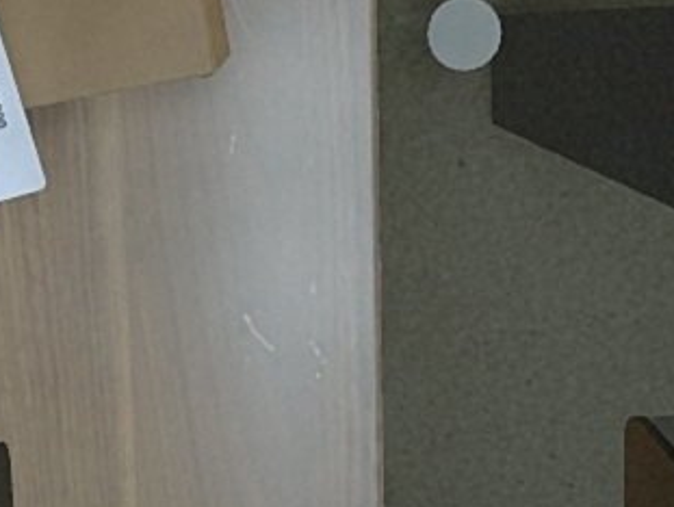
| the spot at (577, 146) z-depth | 3 ft |
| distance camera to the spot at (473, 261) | 4 ft |
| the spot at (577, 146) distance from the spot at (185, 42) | 2 ft |
